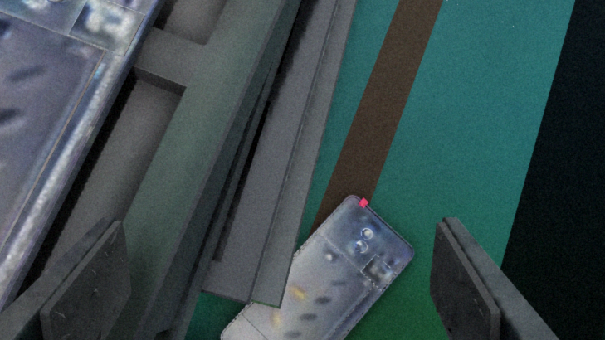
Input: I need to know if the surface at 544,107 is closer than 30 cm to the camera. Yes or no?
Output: No.
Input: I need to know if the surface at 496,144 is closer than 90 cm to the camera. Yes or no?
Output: Yes.
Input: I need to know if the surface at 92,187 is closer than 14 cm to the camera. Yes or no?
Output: No.
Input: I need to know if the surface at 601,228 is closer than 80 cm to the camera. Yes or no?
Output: Yes.
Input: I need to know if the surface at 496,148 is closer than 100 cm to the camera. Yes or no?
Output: Yes.
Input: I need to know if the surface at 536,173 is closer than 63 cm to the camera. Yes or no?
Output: Yes.
